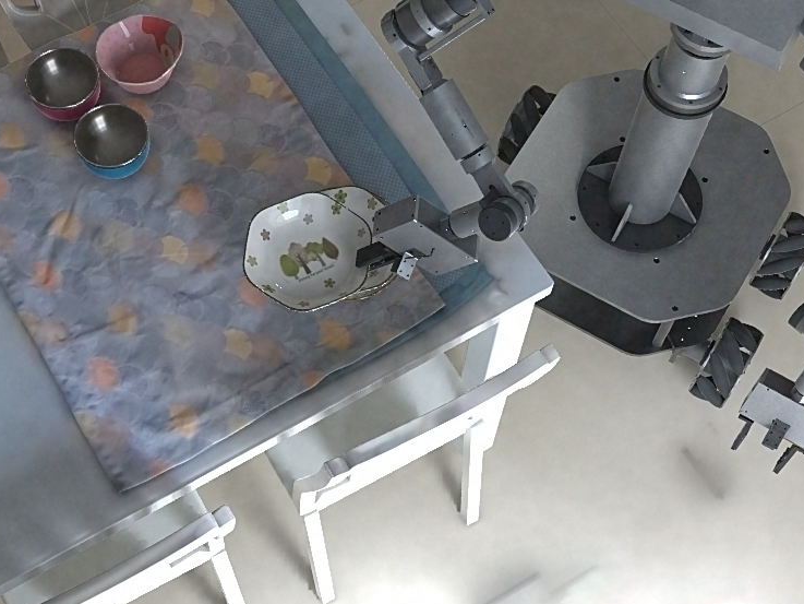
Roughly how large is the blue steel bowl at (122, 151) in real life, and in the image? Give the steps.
True size ≈ 12.6 cm
Edges: (73, 141), (149, 141)
Size in pixels = 149 - 73 = 76 px
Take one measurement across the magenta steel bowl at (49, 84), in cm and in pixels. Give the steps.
True size ≈ 12.7 cm
Edges: (25, 84), (100, 84)
Size in pixels = 100 - 25 = 75 px
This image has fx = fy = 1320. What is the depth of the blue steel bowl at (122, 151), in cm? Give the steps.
Depth = focal length × true size / size in pixels = 1320 × 12.6 / 76 = 218.8 cm
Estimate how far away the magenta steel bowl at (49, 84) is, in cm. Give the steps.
Depth = focal length × true size / size in pixels = 1320 × 12.7 / 75 = 223.5 cm
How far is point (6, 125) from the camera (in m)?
2.23
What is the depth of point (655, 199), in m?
2.55
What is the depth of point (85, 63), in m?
2.23
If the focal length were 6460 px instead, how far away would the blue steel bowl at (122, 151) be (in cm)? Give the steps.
Depth = focal length × true size / size in pixels = 6460 × 12.6 / 76 = 1071.0 cm
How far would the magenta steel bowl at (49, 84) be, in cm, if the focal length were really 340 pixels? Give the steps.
Depth = focal length × true size / size in pixels = 340 × 12.7 / 75 = 57.6 cm
